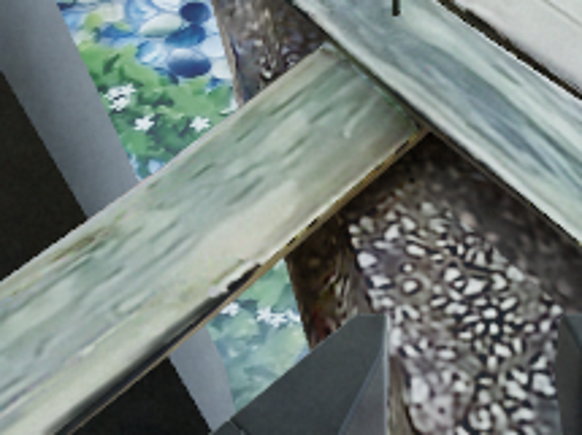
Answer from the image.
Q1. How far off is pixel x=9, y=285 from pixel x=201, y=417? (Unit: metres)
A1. It's about 0.384 metres.

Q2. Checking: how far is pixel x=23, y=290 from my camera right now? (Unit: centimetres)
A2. 17.6 centimetres, roughly.

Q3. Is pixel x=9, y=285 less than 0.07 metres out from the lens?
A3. no

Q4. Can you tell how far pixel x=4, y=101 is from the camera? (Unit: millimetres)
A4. About 296 millimetres from the camera.

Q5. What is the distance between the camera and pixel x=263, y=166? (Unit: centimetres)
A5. 18.7 centimetres.

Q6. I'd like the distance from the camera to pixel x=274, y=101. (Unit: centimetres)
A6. I'd estimate 19.8 centimetres.

